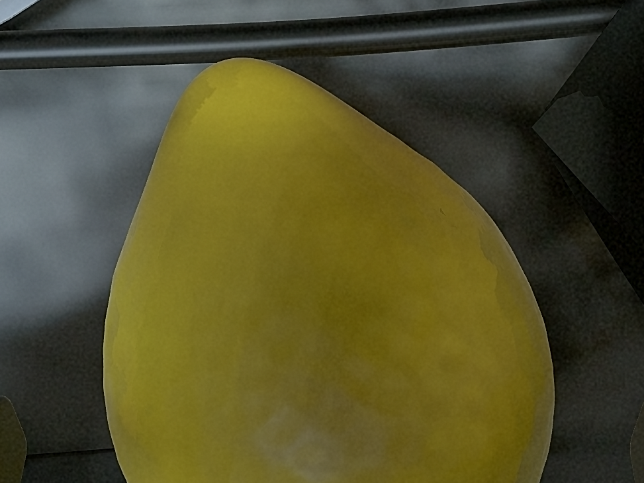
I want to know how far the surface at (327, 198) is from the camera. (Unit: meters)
0.095 m
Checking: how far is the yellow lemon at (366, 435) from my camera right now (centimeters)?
8.8 cm
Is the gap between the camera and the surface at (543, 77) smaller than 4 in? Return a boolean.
false
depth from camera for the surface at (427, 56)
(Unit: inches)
5.2 in
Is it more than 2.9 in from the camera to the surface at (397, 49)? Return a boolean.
true
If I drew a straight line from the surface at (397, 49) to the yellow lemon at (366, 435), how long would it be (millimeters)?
67 mm
